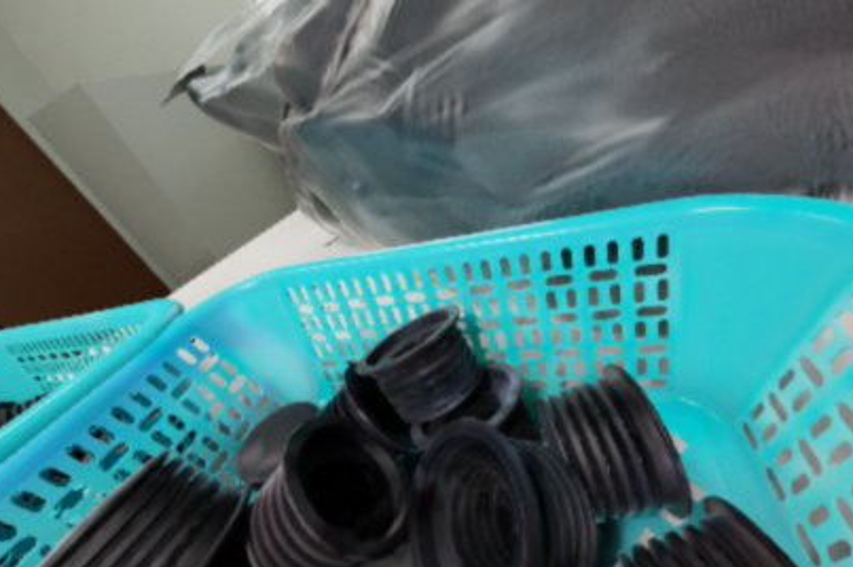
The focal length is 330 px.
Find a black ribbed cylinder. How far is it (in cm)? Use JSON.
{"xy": [525, 529], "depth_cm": 5.4}
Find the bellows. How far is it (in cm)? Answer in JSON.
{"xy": [631, 453], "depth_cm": 7.3}
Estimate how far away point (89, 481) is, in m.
0.094
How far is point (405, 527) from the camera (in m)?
0.082
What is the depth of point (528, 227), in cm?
10.5
